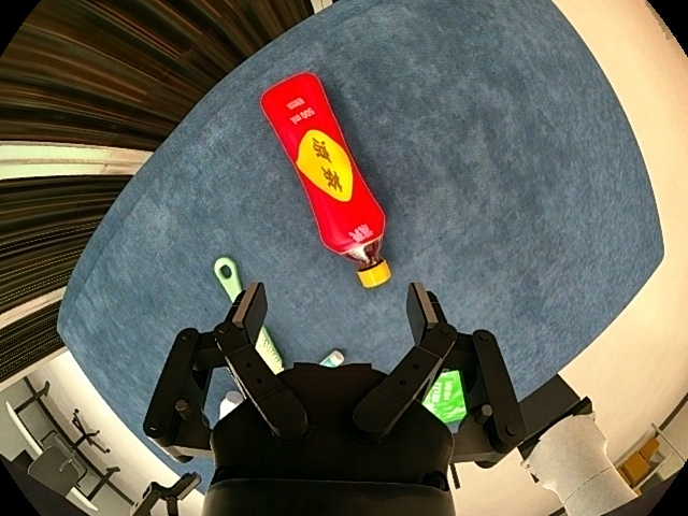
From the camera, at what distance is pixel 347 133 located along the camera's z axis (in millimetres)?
279

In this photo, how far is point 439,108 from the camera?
0.264 m

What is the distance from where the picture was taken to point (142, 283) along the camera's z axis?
0.342 metres

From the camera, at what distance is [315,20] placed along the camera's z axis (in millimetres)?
248

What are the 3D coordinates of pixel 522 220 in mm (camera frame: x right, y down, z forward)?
(217, -45, 282)

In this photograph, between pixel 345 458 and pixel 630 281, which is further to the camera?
pixel 630 281

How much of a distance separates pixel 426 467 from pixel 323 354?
28.6cm

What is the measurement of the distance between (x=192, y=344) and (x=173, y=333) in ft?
1.070

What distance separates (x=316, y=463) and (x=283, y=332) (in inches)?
11.06

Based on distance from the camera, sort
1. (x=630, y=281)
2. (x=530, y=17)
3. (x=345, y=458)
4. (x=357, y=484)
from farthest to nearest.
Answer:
1. (x=630, y=281)
2. (x=530, y=17)
3. (x=345, y=458)
4. (x=357, y=484)

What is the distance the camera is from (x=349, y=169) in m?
0.235

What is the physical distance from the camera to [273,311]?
330 millimetres

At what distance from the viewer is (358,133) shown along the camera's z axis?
0.278 meters

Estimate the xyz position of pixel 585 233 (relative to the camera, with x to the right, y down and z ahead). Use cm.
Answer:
(33.4, -3.4, 27.6)

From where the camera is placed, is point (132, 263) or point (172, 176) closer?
point (172, 176)

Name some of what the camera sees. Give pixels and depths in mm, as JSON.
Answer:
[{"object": "red bottle", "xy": [303, 94], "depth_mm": 218}]

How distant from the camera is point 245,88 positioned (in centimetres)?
27.4

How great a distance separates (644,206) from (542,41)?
313 millimetres
